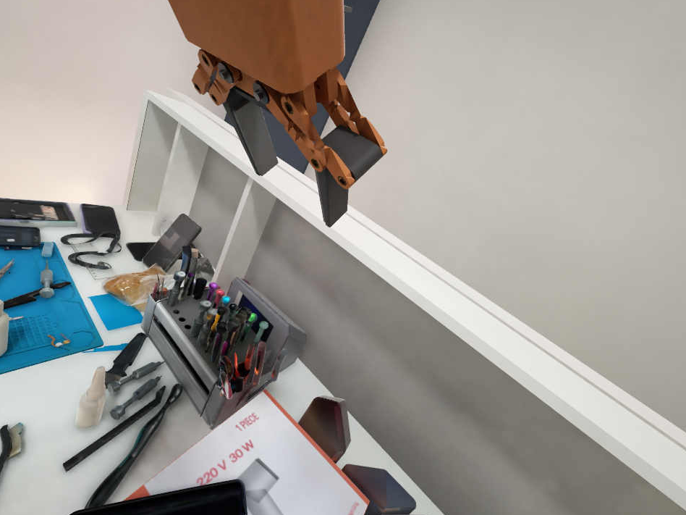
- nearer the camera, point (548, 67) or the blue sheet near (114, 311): blue sheet near (114, 311)
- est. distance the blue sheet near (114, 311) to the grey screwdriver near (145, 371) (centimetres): 16.2
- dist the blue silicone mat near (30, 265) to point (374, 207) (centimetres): 123.1
